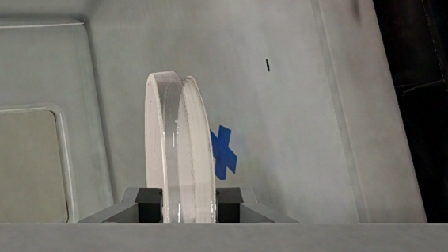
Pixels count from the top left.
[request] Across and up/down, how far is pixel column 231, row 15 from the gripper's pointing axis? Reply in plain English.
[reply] It's 19 millimetres to the right and 75 millimetres up in the gripper's frame.
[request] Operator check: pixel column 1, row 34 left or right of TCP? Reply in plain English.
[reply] Left, judging by the image.
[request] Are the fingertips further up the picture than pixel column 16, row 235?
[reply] Yes.
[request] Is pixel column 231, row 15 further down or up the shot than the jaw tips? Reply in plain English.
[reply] In the shot, pixel column 231, row 15 appears further up.
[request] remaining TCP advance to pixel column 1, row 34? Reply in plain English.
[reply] Approximately 198 millimetres.
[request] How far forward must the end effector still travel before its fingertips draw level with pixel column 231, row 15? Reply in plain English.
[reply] Estimated 32 millimetres.
